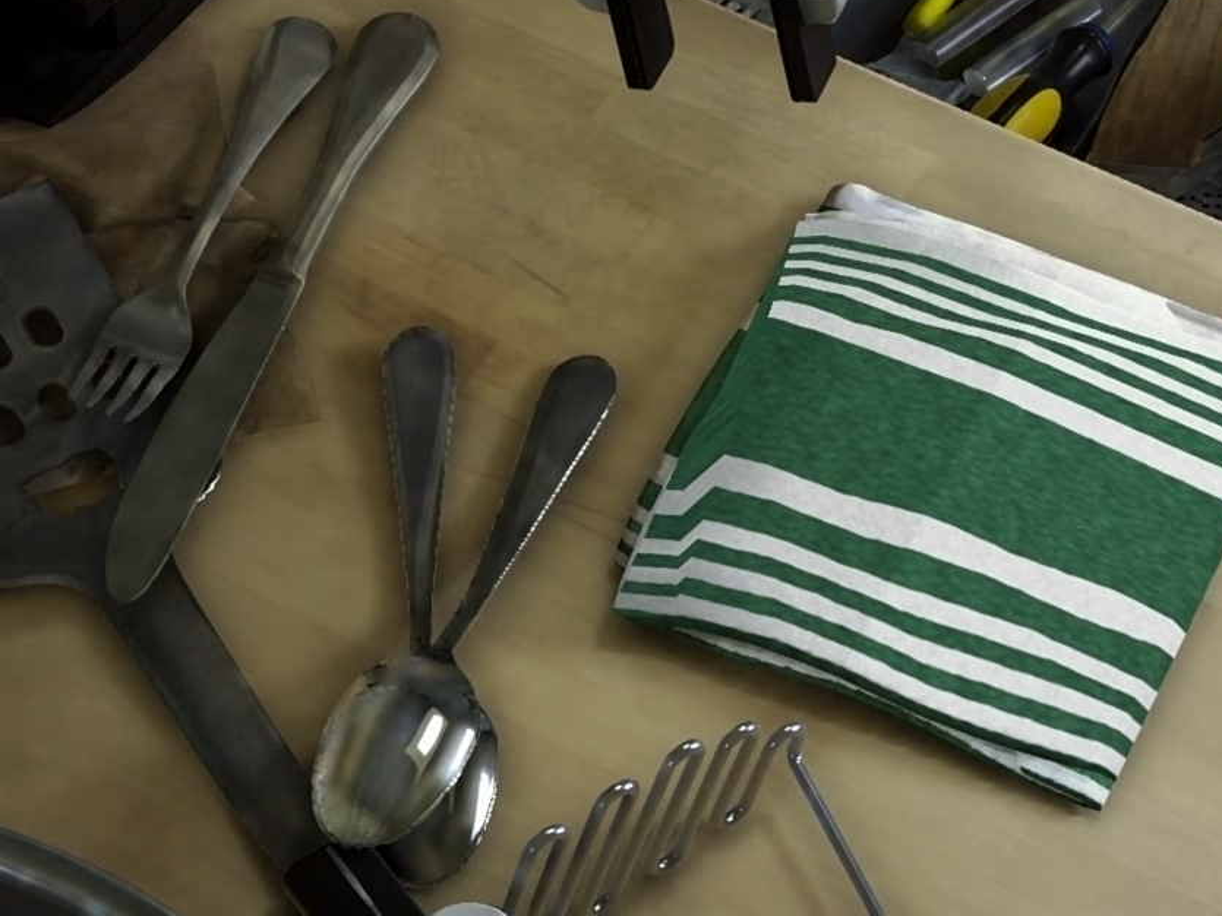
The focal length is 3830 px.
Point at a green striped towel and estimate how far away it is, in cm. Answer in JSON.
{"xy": [994, 495], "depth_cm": 113.0}
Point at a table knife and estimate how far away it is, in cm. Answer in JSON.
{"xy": [169, 483], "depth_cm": 113.0}
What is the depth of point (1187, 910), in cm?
105.8
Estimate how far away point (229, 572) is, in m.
1.12
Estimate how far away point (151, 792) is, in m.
1.07
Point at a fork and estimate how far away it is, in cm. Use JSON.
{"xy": [280, 82], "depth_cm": 123.0}
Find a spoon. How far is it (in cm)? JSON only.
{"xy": [407, 733], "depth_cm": 105.4}
